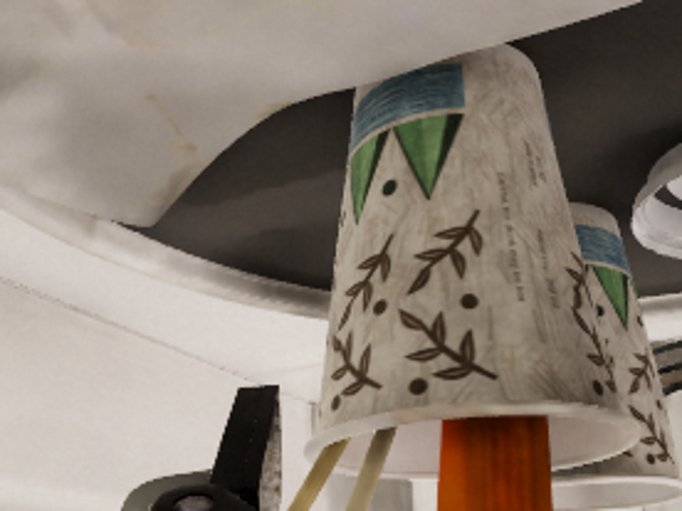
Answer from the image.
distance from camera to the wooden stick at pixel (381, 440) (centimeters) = 20.7
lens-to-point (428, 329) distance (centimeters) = 20.2
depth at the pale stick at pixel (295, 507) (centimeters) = 21.0
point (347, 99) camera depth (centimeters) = 27.8
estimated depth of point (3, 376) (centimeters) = 44.6
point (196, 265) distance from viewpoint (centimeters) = 38.6
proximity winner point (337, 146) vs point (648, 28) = point (648, 28)
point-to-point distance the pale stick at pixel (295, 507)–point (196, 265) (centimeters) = 19.1
